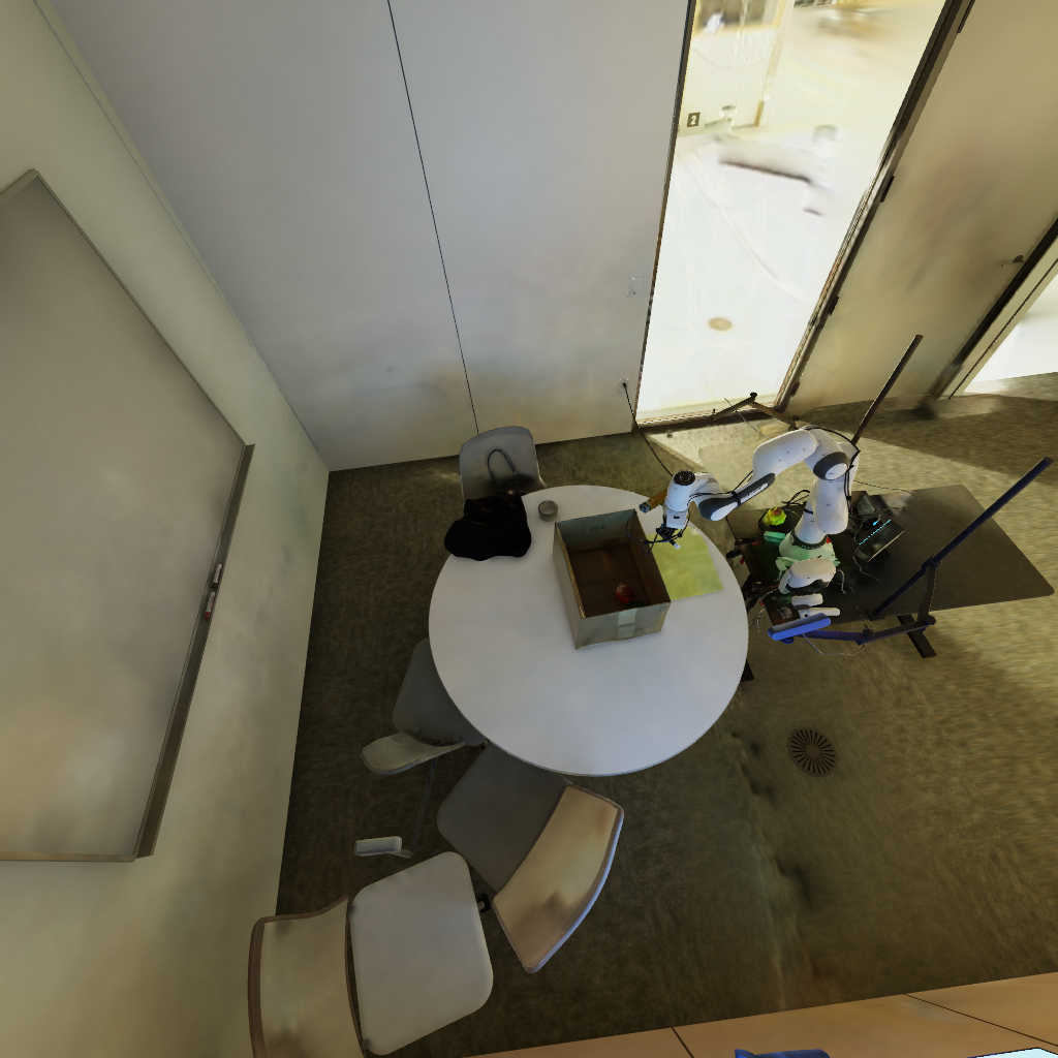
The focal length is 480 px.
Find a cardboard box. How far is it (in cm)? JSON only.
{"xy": [592, 581], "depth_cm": 217.4}
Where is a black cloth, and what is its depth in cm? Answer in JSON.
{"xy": [487, 539], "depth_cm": 227.4}
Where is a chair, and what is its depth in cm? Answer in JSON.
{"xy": [439, 940], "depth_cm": 168.3}
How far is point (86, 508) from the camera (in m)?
1.516
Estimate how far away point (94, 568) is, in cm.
150.9
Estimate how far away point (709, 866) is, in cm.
212.1
